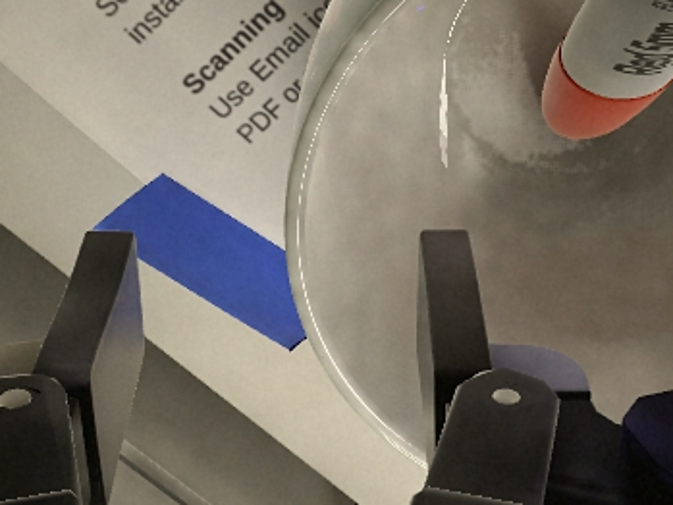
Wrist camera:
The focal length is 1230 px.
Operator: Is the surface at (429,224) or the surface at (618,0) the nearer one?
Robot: Looking at the surface at (429,224) and the surface at (618,0), the camera sits closer to the surface at (618,0).
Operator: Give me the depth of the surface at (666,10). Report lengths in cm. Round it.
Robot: The camera is separated from the surface at (666,10) by 18 cm.
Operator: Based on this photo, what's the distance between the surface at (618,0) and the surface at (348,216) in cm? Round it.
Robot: The distance of the surface at (618,0) from the surface at (348,216) is about 9 cm.
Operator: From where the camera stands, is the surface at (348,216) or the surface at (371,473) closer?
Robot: Weighing the surface at (348,216) against the surface at (371,473) for camera distance, the nearer is the surface at (348,216).
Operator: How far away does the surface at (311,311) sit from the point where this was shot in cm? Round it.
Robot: In this image, the depth of the surface at (311,311) is roughly 21 cm.
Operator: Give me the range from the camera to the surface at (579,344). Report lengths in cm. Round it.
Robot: The camera is separated from the surface at (579,344) by 27 cm.
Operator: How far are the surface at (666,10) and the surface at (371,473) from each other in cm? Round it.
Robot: The surface at (666,10) and the surface at (371,473) sit about 19 cm from each other.
